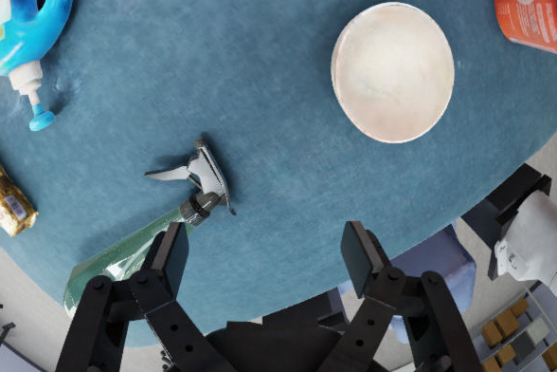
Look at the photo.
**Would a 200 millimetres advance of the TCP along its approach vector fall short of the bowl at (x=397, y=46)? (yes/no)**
no

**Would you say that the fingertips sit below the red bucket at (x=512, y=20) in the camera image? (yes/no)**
yes

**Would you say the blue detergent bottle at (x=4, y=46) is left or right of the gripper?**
left

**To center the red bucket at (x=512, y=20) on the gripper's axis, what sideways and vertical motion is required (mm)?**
297 to the right, 179 up

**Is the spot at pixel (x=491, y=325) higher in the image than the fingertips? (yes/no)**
no

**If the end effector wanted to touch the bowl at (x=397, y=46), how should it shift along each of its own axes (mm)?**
133 to the right, 109 up, 126 forward

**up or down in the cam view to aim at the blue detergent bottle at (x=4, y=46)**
up

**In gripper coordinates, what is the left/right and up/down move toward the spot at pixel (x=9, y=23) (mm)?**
224 to the left, 151 up

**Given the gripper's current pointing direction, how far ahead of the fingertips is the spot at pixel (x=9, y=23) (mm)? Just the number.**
64

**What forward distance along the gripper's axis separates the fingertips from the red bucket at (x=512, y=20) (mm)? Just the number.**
108

